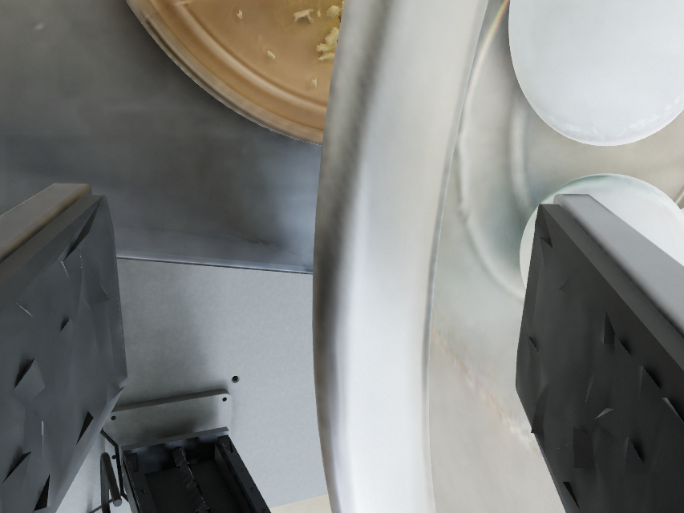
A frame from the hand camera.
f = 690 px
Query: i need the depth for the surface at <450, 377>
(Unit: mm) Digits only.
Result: 175
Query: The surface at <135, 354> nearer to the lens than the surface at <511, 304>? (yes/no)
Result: No.
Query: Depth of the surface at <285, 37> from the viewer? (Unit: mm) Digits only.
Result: 328
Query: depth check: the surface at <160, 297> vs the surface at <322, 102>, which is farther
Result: surface at <160, 297>
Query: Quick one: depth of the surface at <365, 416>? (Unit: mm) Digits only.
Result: 65
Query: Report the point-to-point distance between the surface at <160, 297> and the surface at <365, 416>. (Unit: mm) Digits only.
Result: 857
